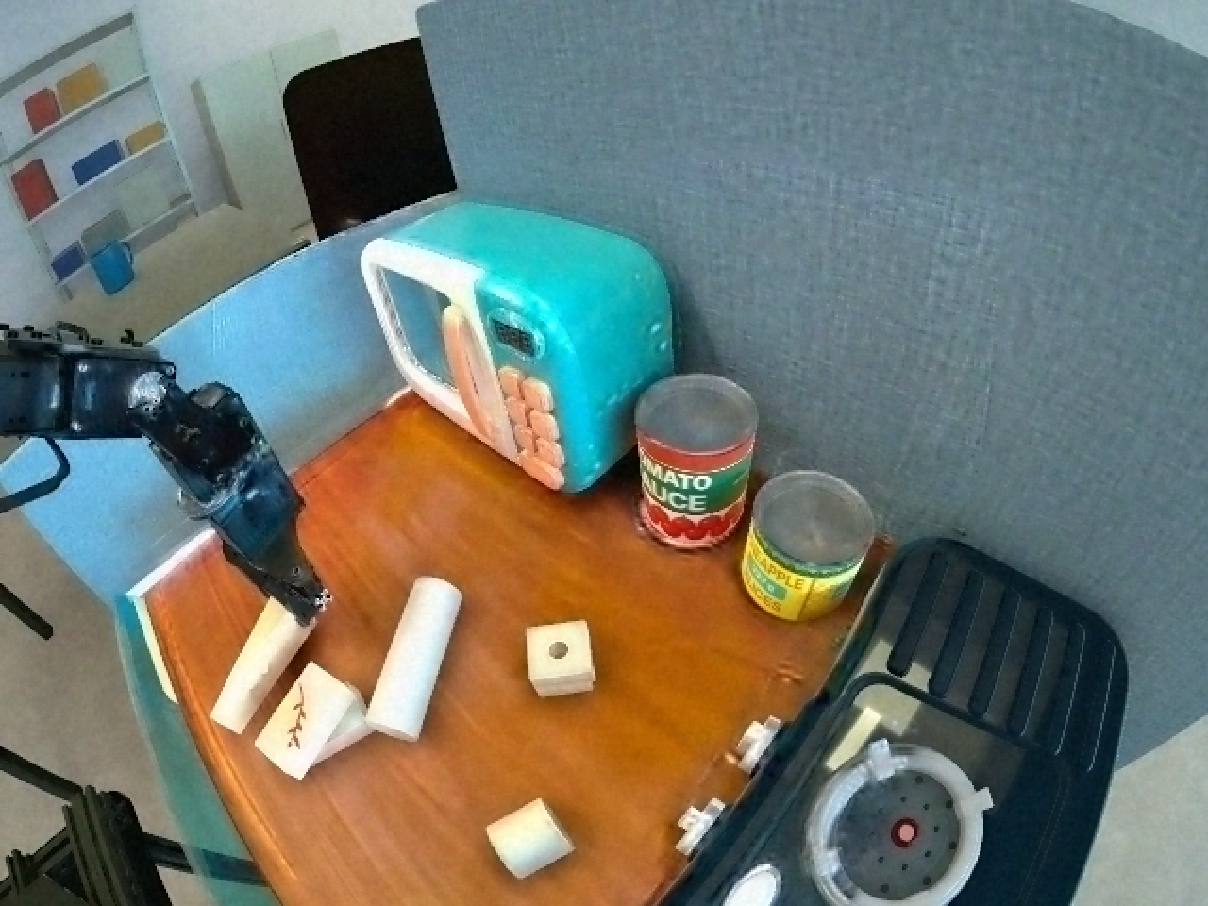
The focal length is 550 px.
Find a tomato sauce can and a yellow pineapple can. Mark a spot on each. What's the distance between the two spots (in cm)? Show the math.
Tomato sauce can: pixel (689, 446), depth ≈ 29.7 cm
Yellow pineapple can: pixel (788, 542), depth ≈ 27.2 cm
Offset across the image ≈ 6.9 cm
Depth offset = 29.7 − 27.2 = 2.5 cm
Total distance = √(offset across the image² + depth offset²) = √(6.9² + 2.5²) = 7.3 cm
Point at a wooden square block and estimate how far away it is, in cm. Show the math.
Pixel: (578, 635)
Edge pixels: (528, 659), (590, 650)
Size in the image = √((590 − 528)² + (659 − 650)²) = 63 px
Physical size ≈ 3.1 cm
Distance = focal length × physical size ÷ size in the image = 550 × 3.1 ÷ 63 = 27.1 cm
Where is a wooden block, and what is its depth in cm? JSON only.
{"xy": [327, 703], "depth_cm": 24.5}
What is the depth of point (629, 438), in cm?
34.8
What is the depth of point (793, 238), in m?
0.252
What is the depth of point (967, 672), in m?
0.212
